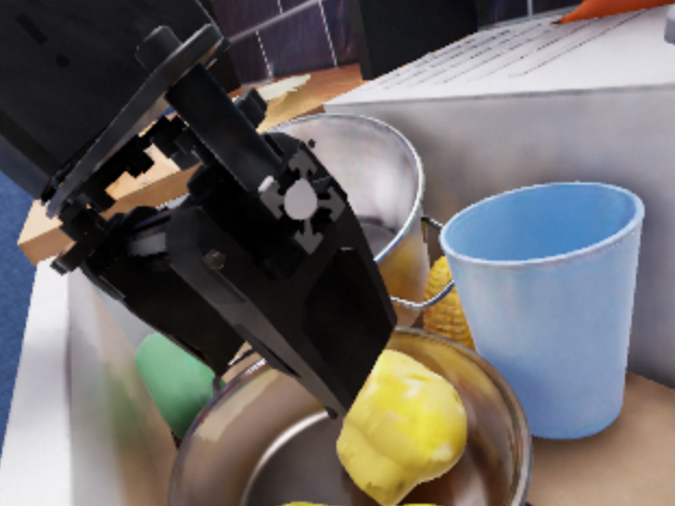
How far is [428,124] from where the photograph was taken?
180mm

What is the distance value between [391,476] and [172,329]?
0.235 feet

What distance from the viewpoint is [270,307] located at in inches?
2.45

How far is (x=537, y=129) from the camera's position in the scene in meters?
0.14

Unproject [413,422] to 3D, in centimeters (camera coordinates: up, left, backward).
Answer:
(-4.6, -1.8, -11.2)

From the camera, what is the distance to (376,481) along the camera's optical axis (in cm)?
11.3

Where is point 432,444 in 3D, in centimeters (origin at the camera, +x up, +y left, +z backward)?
(-5.1, -2.3, -11.0)

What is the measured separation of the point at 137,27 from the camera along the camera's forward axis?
7.9 cm

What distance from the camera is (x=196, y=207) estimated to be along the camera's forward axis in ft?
0.19

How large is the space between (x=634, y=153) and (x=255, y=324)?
110 millimetres

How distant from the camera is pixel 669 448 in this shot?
0.12 m

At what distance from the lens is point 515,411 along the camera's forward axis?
0.352ft
